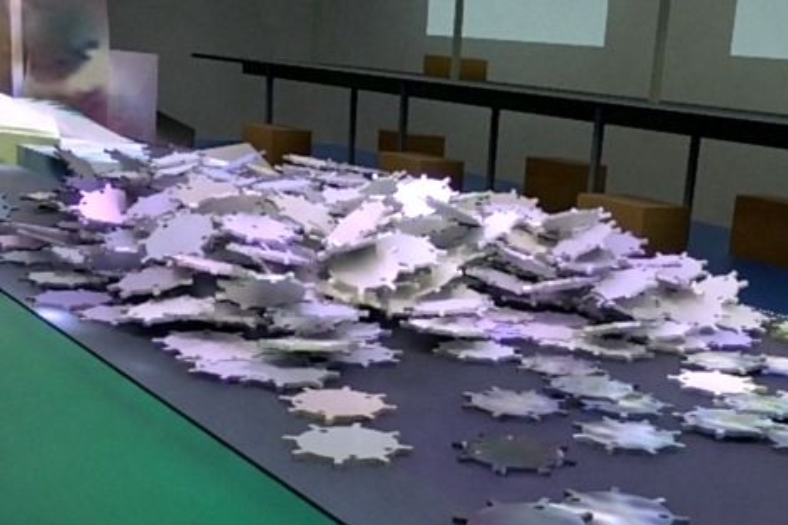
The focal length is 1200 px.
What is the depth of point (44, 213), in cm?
85.6
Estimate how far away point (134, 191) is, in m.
0.70
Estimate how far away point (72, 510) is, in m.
0.34
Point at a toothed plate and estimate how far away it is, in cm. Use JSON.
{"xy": [731, 427], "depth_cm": 46.3}
